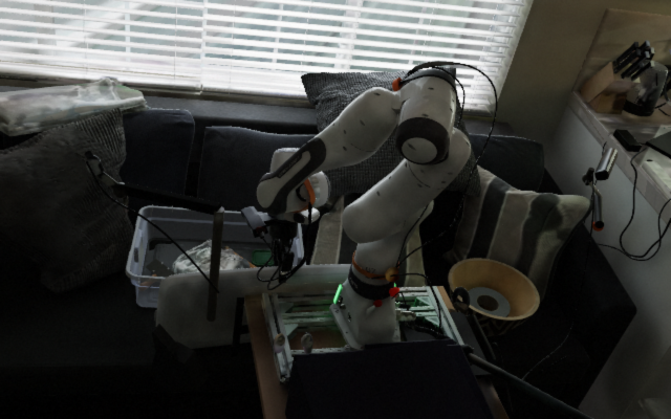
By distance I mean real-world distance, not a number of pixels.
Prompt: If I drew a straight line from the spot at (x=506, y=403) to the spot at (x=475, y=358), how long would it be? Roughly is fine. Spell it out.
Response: eighty-seven centimetres

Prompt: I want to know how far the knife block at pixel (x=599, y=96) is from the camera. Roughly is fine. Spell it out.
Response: two hundred sixty-three centimetres

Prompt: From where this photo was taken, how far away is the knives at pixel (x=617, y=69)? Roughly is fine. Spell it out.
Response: two hundred fifty-three centimetres

